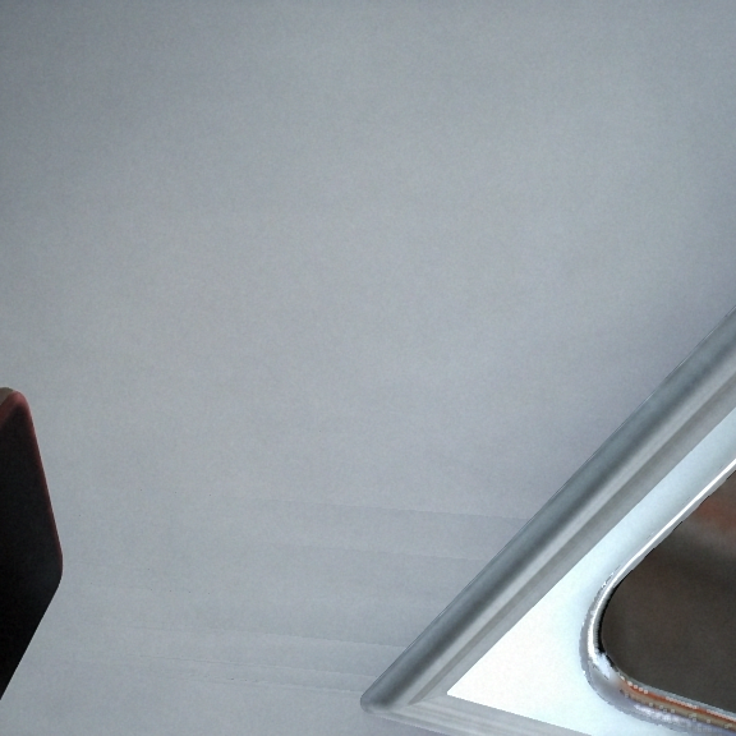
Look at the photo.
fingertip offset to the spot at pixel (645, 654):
46 millimeters right, 190 millimeters down, 171 millimeters forward
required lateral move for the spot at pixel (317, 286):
left
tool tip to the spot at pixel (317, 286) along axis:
108 millimeters
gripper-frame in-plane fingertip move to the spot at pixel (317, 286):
36 millimeters left, 37 millimeters down
